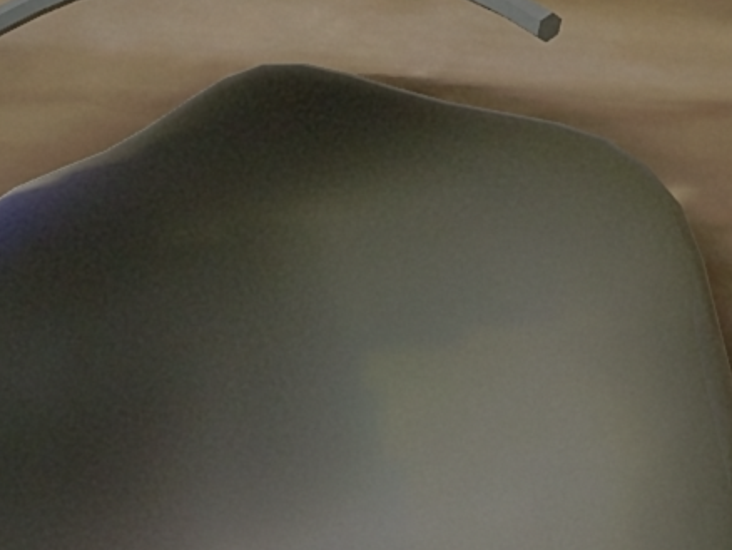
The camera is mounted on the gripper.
1. What's the distance from my viewpoint to point 483,515? Report lengths in mm.
approx. 106 mm
2. Give me the depth of point 492,101. Report lengths in mm.
approx. 161 mm
3. Which would the camera see as farther away: point 284,462 or point 189,27?
point 189,27
